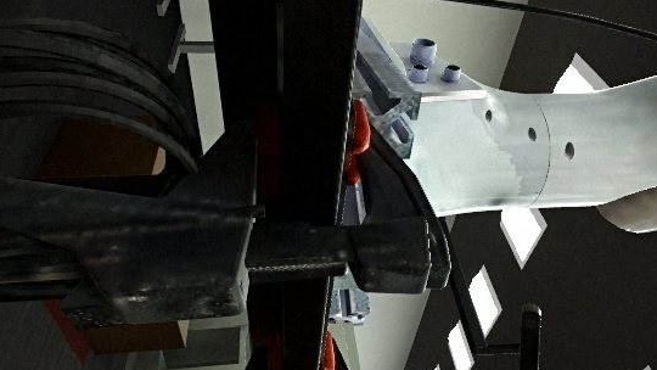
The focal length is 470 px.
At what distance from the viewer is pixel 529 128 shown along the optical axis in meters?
0.395

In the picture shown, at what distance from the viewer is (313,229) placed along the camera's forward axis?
195mm

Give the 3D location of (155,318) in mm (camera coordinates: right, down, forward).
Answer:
(-64, 50, 176)

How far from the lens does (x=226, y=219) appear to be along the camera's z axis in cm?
18.9

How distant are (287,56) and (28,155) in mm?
1480

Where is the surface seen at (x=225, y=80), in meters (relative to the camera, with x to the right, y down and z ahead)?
(-0.052, -0.053, 0.239)

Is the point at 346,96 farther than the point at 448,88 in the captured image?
No

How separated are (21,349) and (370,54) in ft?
4.612

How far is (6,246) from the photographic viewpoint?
177 millimetres

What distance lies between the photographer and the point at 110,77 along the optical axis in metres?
0.178

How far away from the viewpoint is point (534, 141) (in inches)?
15.21

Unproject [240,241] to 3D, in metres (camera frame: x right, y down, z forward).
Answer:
(-0.034, 0.022, 0.181)

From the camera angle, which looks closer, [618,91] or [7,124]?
[618,91]

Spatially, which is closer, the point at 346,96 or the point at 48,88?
the point at 346,96

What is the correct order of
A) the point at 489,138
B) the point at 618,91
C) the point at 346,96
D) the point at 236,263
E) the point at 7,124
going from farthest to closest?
1. the point at 7,124
2. the point at 618,91
3. the point at 489,138
4. the point at 236,263
5. the point at 346,96

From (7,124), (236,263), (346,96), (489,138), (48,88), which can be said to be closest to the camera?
(346,96)

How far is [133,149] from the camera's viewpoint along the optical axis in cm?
150.4

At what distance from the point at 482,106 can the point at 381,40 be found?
10.4 centimetres

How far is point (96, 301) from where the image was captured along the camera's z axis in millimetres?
169

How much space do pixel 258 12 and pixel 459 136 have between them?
213mm

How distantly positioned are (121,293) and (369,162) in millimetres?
124

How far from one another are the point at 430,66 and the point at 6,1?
4.359ft

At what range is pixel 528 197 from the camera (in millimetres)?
408
